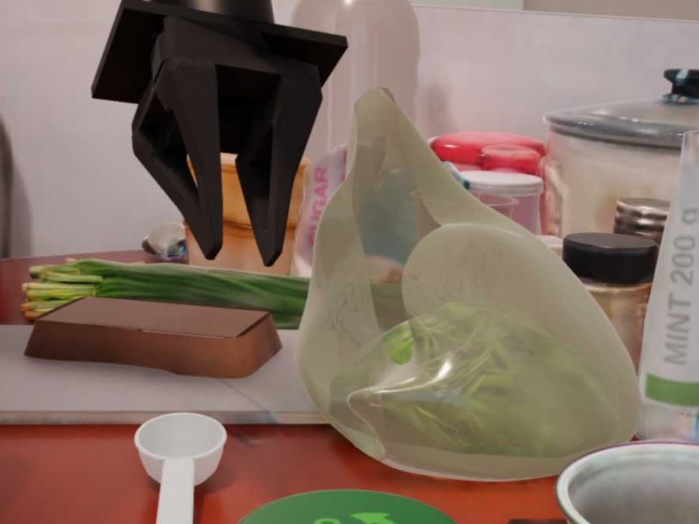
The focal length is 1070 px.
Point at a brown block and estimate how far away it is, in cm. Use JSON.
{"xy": [96, 329], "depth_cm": 71.6}
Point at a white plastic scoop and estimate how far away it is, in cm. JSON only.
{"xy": [186, 445], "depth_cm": 57.6}
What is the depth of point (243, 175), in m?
0.51
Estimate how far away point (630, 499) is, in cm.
41.3
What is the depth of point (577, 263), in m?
0.71
